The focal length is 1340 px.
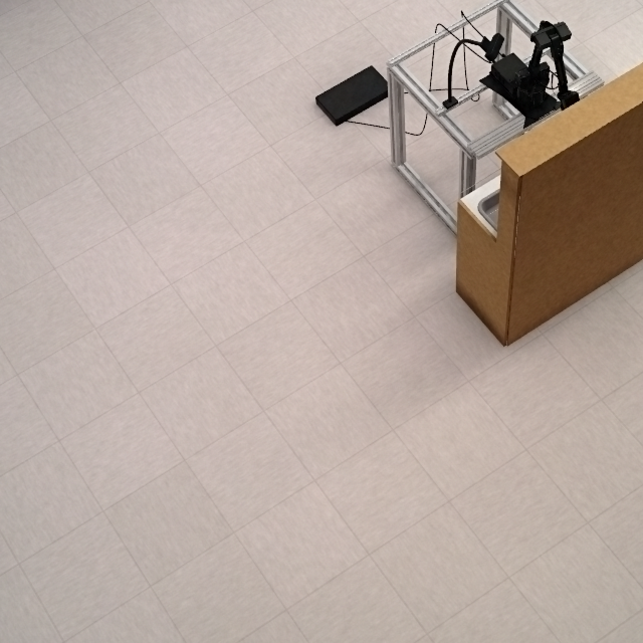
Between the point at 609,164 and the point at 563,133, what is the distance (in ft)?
0.881

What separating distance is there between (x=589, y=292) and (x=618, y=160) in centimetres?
72.0

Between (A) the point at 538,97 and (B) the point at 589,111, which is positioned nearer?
(B) the point at 589,111

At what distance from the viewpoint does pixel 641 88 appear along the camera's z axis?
12.329 feet

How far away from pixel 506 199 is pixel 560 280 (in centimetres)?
61.1

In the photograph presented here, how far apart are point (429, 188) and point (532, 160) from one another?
111.3 centimetres

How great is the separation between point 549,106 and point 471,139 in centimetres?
26.5

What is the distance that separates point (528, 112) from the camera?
165.49 inches

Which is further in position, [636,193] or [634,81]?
[636,193]

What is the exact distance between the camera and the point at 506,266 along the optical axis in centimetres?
405.9

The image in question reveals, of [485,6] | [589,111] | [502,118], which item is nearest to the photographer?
[589,111]

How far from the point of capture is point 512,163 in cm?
366.1

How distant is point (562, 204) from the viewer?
3.911 m

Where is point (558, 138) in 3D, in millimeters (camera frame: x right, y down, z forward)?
(652, -505, 3693)

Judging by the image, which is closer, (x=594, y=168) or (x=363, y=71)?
(x=594, y=168)

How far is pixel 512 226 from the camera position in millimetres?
3857

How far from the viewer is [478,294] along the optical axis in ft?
14.437

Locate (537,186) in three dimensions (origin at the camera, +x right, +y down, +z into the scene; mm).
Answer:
(601, -377, 3736)

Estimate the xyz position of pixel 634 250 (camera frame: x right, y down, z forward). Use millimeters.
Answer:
(1048, -237, 4486)

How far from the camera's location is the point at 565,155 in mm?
3697

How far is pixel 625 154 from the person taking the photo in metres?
3.911

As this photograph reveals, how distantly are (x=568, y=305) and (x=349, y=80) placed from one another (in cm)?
123.7

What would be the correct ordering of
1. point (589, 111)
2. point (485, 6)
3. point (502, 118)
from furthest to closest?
point (502, 118)
point (485, 6)
point (589, 111)
